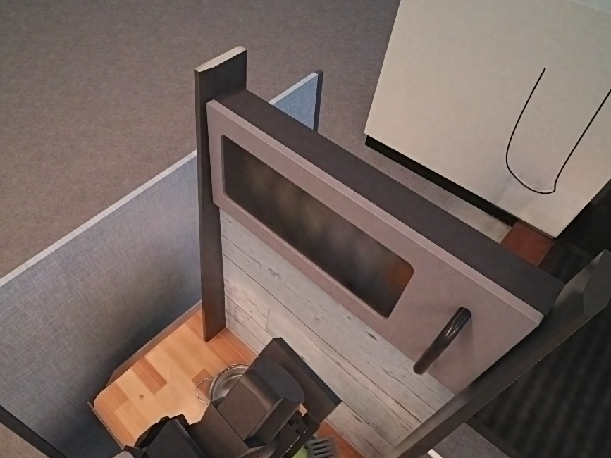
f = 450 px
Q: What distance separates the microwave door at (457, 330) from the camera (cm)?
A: 32.8 cm from the camera.
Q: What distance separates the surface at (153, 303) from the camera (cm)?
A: 86.0 cm from the camera.
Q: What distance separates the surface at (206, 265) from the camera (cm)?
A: 60.6 cm from the camera.
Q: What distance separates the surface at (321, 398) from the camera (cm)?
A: 44.2 cm from the camera.
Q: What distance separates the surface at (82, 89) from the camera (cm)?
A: 198.3 cm from the camera.
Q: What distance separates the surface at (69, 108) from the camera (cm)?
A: 189.1 cm from the camera.
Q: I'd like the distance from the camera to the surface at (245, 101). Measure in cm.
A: Roughly 41.4 cm.
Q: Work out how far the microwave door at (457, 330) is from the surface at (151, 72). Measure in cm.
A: roughly 216.0 cm
